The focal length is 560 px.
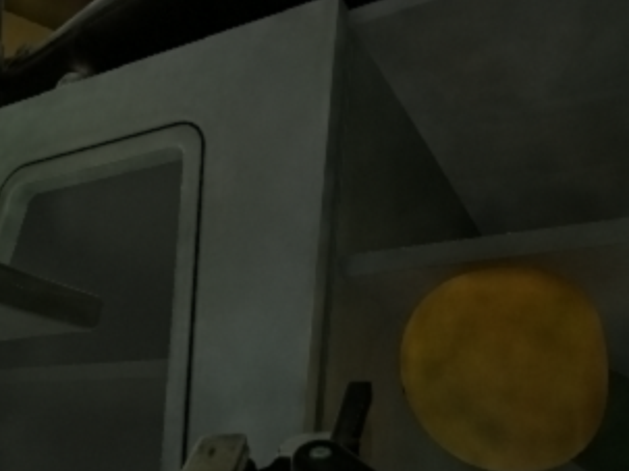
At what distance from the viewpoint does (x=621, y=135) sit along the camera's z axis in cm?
28.1

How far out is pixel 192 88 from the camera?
0.883 ft

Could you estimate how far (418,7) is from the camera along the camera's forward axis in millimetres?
234

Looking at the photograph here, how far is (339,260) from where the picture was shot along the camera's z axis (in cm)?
20.4

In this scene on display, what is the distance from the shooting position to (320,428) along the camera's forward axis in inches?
6.94

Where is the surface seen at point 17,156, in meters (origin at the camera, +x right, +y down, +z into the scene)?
(-0.148, -0.036, 0.321)

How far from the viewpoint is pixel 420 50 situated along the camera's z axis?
0.253 metres

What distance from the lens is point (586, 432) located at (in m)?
0.147

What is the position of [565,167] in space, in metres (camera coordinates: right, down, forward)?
(0.144, -0.037, 0.310)

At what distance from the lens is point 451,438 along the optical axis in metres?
0.154

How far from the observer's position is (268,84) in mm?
245

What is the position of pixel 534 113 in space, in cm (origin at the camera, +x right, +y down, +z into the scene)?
(11.0, -5.8, 27.6)
